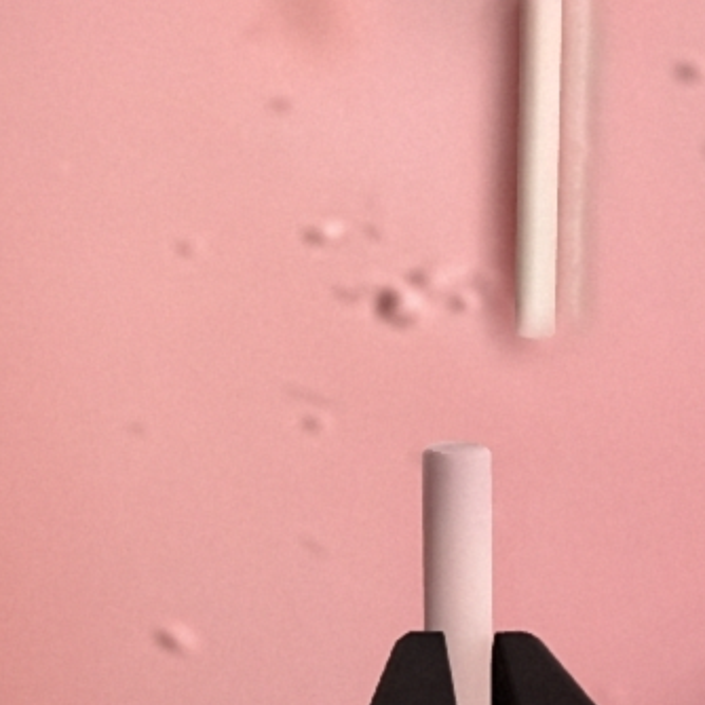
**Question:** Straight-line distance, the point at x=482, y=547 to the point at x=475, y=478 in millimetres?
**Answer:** 5

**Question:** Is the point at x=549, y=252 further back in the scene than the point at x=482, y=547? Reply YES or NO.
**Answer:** YES

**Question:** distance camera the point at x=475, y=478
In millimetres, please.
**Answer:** 101

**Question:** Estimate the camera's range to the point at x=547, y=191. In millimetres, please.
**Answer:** 169

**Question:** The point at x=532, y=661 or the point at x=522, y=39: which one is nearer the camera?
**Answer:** point at x=532, y=661

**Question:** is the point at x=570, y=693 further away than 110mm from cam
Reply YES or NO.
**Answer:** NO

